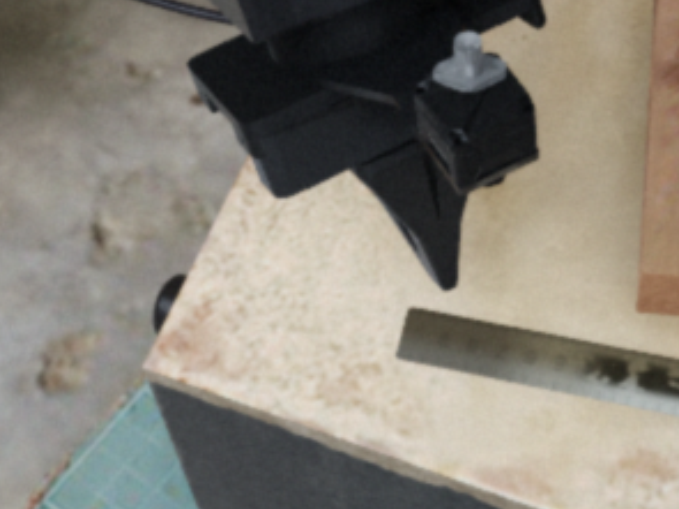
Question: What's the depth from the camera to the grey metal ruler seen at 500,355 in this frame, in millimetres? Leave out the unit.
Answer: 621

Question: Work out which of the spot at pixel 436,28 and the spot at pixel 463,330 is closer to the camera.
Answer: spot at pixel 436,28

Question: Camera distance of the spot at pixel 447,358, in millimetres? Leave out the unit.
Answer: 622

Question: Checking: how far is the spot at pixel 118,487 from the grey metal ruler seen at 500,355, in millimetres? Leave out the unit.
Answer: 398

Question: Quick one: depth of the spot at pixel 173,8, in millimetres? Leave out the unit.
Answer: 1132

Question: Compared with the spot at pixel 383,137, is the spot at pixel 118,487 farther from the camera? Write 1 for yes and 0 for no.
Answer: 1

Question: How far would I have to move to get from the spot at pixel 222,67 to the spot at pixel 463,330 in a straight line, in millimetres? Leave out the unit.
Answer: 128

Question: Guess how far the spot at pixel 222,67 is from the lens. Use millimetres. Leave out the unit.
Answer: 576

